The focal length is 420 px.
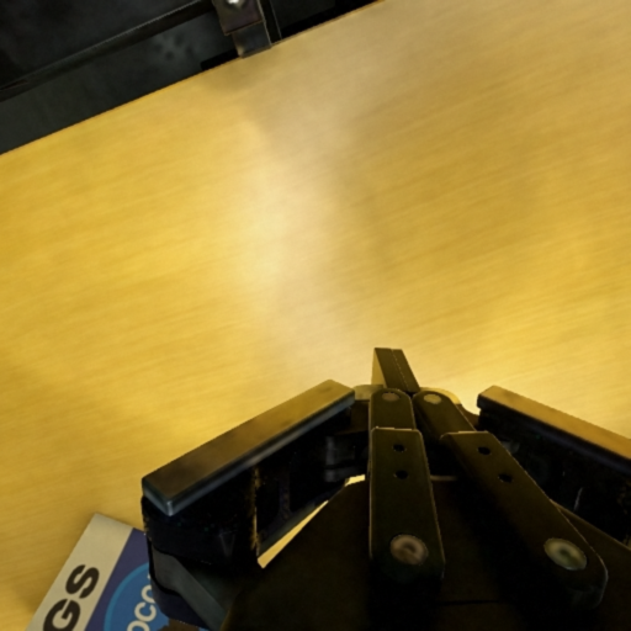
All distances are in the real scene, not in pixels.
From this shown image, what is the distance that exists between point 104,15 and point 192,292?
14.1cm

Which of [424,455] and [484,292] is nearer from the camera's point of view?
[424,455]

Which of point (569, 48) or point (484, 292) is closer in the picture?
point (569, 48)

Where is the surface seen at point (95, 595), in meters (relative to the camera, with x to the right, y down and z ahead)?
(-0.144, 0.184, 0.275)

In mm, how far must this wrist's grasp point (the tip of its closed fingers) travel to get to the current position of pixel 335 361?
100

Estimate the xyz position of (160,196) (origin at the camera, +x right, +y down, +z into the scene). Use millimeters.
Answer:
(-85, -65, 231)

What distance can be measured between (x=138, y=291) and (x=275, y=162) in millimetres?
112

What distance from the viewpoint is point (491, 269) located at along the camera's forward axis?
0.797ft

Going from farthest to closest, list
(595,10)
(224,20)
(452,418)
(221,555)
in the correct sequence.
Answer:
(595,10) > (224,20) > (452,418) > (221,555)

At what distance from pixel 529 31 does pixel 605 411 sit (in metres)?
0.232

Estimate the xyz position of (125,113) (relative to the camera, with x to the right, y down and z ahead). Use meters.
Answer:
(-0.098, -0.103, 0.215)

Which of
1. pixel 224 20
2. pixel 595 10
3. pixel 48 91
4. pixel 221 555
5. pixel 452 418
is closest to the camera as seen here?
pixel 221 555

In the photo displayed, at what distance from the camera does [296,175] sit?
22.5 cm

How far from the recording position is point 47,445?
0.976ft

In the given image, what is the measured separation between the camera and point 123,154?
0.223 m

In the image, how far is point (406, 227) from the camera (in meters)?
0.235

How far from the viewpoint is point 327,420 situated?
11.1 centimetres

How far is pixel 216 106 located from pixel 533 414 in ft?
0.654

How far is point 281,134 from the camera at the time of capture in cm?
21.8

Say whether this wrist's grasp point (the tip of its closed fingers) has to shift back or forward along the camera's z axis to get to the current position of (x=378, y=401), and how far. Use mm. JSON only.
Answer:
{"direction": "back", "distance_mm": 49}

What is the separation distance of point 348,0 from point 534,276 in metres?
0.528

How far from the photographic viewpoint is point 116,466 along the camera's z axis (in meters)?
0.304

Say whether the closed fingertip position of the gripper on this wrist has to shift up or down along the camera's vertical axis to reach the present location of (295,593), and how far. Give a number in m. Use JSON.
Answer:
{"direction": "down", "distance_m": 0.022}

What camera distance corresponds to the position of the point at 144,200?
0.760ft

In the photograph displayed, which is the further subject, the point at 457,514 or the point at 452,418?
the point at 452,418

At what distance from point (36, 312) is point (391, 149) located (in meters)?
0.231

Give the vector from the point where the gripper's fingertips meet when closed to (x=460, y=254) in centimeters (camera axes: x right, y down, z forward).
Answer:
(5.4, -5.7, 7.0)
